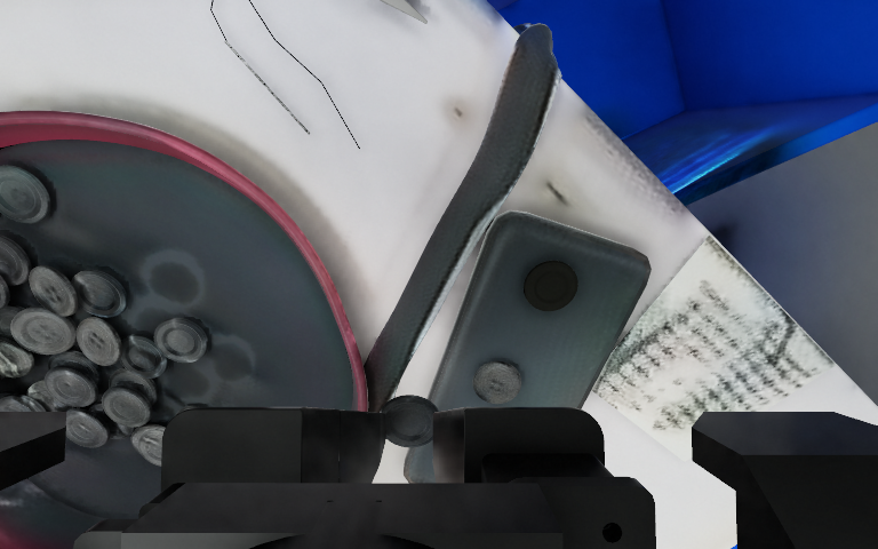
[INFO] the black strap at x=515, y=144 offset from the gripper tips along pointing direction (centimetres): 0.6
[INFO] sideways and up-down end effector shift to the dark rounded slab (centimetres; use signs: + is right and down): +6.7, -2.4
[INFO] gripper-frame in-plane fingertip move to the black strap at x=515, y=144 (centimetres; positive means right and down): +4.3, -11.4
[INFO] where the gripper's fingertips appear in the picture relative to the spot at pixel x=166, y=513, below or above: above
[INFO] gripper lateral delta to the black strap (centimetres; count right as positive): +4.3
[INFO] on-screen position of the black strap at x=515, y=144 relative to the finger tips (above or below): above
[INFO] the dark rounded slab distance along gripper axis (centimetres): 3.7
